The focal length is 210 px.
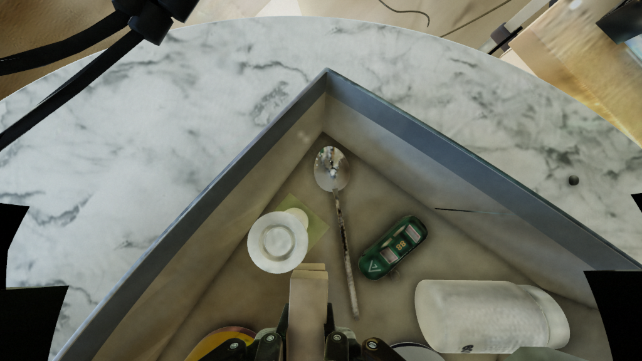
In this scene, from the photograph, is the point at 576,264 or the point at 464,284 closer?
the point at 576,264

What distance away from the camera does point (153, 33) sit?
0.228 feet

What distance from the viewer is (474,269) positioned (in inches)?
8.06

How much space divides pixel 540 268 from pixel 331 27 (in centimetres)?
28.5

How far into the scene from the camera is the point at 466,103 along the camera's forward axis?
21.7 centimetres

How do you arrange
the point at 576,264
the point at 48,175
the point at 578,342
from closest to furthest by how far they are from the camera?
the point at 576,264 → the point at 578,342 → the point at 48,175

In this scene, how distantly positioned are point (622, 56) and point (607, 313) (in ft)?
1.48

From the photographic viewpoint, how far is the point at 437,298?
0.537 feet

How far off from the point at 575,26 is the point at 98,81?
539 mm

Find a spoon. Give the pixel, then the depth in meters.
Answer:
[338,171], 0.205 meters

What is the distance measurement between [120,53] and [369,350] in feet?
0.54

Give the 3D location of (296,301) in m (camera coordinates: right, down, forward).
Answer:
(-0.016, 0.076, 0.134)

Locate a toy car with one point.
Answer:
[382, 254]

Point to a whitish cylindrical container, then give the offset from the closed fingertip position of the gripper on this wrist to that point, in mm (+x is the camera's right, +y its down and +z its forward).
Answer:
[268, 239], offset (-21, -69, -41)

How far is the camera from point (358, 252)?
0.670 feet

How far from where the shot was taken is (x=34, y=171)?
20.7cm

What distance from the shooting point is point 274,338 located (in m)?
0.12

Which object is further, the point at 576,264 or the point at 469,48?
the point at 469,48

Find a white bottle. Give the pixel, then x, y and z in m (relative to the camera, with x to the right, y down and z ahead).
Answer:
(516, 323), at (0.142, 0.104, 0.154)

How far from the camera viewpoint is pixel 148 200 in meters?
0.21

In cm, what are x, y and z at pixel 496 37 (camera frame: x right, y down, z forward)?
(30.8, -24.9, 36.9)
